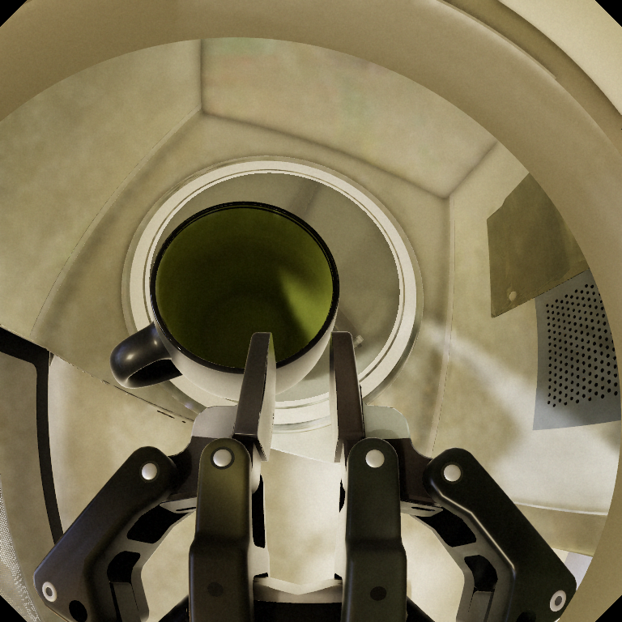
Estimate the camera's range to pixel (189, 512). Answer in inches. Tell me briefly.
Along the camera's viewing axis, pixel (189, 512) is 2.5 in out.
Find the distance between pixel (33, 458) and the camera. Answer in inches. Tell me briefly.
Pixel (33, 458) sits 5.7 in from the camera.
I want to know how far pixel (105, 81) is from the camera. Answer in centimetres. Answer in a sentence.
Relative to the camera, pixel (105, 81) sits at a depth of 13.4 cm.
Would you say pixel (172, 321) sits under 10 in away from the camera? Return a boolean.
True
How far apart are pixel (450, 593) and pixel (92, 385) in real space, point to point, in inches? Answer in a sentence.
Measured point to point, pixel (450, 593) and pixel (92, 385) are 19.2 in apart.
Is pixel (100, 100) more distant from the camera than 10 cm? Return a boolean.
True
